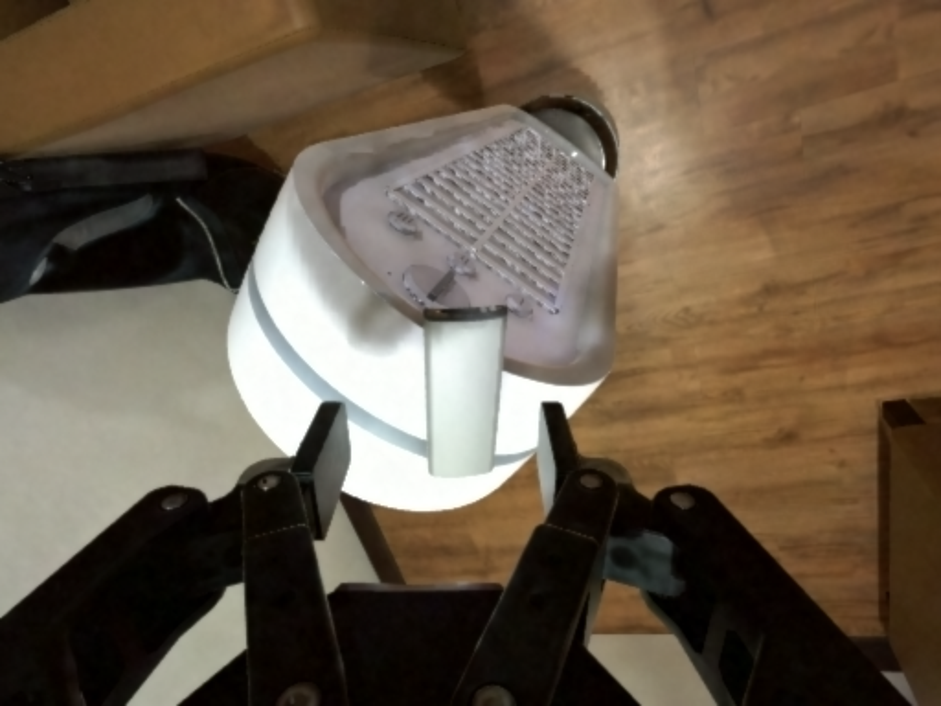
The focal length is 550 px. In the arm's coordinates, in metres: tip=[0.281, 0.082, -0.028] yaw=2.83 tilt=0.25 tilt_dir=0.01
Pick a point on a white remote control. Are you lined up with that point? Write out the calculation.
White remote control: pixel (456, 425)
Going straight down, the gripper lands at: (475, 355)
Error right in the image ≈ -0.009 m
Error up in the image ≈ -0.038 m
Image right, in the arm's axes = (cos(yaw), sin(yaw)) = (cos(2.83), sin(2.83)) = (-0.952, 0.307)
Image up, in the arm's axes = (-sin(yaw), cos(yaw)) = (-0.307, -0.952)
Move = error right × image right + error up × image up = -0.009 × (-0.952, 0.307) + (-0.038) × (-0.307, -0.952) = (0.020, 0.033) m
Target = tip + move = (0.281, 0.082) + (0.020, 0.033) = (0.301, 0.115) m
Distance to move = √(0.020² + 0.033²) = 0.039 m
Lined up (within 0.02 m)? 0.039 ≥ 0.02, so no
